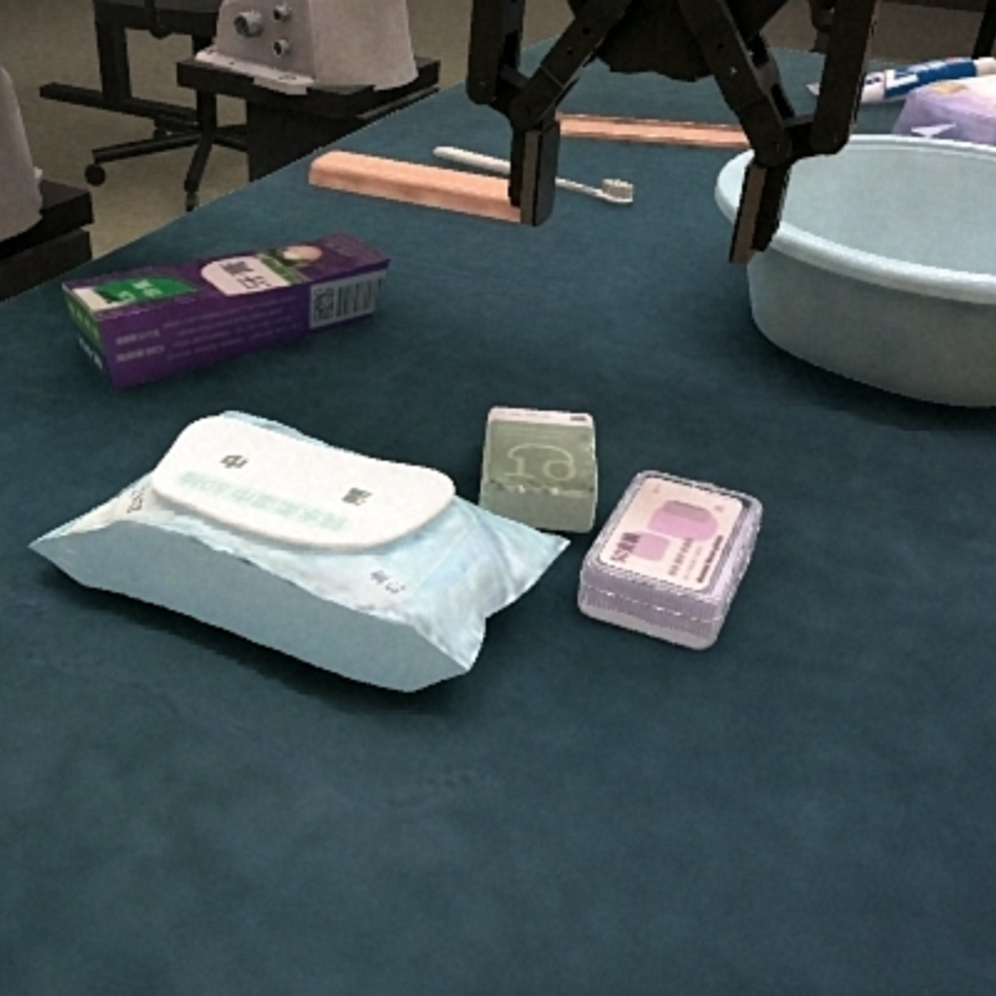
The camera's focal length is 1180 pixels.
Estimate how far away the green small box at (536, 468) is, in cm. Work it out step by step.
True size ~ 5.1 cm
Edges: (483, 464), (597, 474)
Apparent size = sqrt((597 - 483)**2 + (474 - 464)**2) = 114 px
Distance from the camera = focal length * true size / apparent size = 1180 * 5.1 / 114 = 52.8 cm
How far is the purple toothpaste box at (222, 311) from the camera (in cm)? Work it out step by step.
True size ~ 18.2 cm
Edges: (77, 338), (383, 283)
Apparent size = sqrt((383 - 77)**2 + (338 - 283)**2) = 311 px
Distance from the camera = focal length * true size / apparent size = 1180 * 18.2 / 311 = 69.1 cm
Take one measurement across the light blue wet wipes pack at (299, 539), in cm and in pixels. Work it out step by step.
True size ~ 8.6 cm
Edges: (263, 644), (333, 446)
Apparent size = sqrt((333 - 263)**2 + (644 - 446)**2) = 210 px
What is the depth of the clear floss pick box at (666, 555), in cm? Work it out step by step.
True size ~ 5.8 cm
Edges: (600, 535), (741, 578)
Apparent size = sqrt((741 - 600)**2 + (578 - 535)**2) = 147 px
Distance from the camera = focal length * true size / apparent size = 1180 * 5.8 / 147 = 46.6 cm
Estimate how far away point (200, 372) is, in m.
0.659
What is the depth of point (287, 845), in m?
0.382
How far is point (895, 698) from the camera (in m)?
0.448
